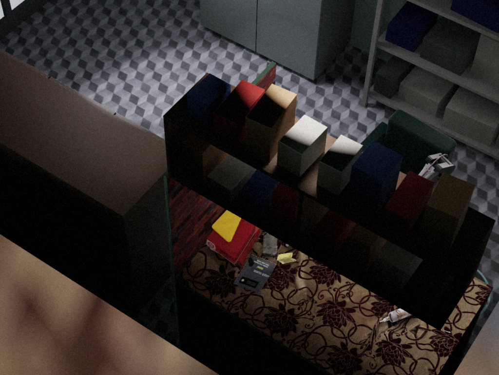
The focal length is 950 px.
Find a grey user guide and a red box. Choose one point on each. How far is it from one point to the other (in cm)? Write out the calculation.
Grey user guide: at (252, 276), depth ≈ 442.3 cm
Red box: at (243, 230), depth ≈ 445.2 cm
Difference across the image ≈ 21.5 cm
Depth difference = 445.2 - 442.3 = 2.9 cm
Distance = √(difference across the image² + depth difference²) = √(21.5² + 2.9²) = 21.7 cm
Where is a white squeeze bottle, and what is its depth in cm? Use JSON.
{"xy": [393, 316], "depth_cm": 424.3}
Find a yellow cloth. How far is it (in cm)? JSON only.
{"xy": [225, 227], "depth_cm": 442.8}
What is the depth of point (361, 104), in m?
6.009
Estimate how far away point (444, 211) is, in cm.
302.7
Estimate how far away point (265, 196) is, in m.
3.617
